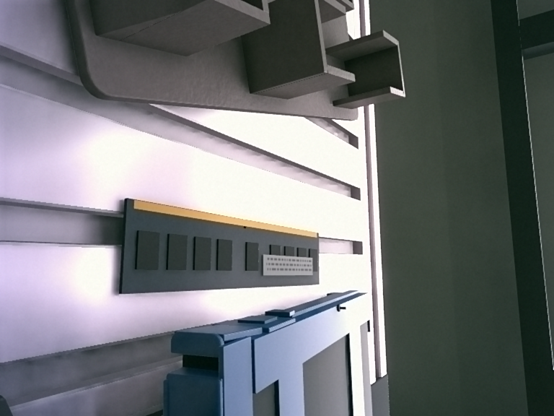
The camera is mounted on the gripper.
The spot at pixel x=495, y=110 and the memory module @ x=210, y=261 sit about 146.6 cm from each other.
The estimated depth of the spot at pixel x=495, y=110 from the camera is 137.1 cm.
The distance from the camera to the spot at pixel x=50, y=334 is 11.0 cm.
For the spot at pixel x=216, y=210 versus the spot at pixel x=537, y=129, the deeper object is the spot at pixel x=537, y=129.
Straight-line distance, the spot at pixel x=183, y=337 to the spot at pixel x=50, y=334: 3.5 cm.
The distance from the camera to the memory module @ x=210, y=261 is 16.0 cm.
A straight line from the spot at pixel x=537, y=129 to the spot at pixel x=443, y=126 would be 28.4 cm long.
